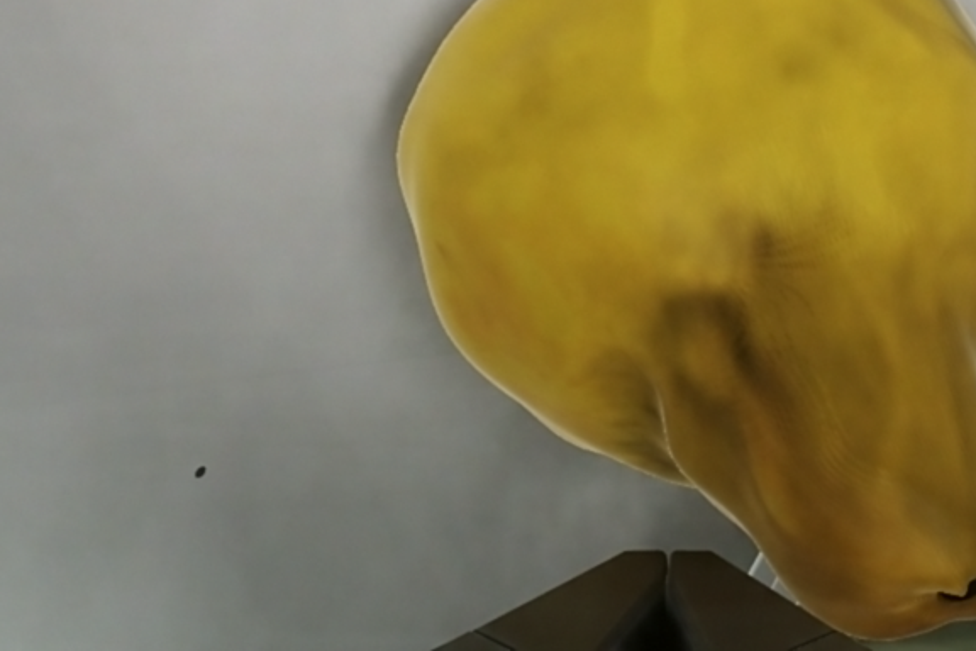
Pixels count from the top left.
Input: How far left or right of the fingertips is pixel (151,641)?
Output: The sideways correction needed to align the end effector with pixel (151,641) is 9.6 centimeters left.
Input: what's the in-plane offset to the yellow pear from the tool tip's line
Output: For a straight-on approach to the yellow pear, shift the end effector 0.0 centimeters left and 3.1 centimeters up.
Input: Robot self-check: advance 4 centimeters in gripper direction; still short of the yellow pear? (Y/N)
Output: N
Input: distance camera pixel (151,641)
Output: The camera sees pixel (151,641) at a depth of 28.3 centimeters.
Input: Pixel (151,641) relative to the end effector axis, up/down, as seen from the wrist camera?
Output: The up/down move of the end effector in its own frame that lines it up with pixel (151,641) is 8.1 centimeters down.
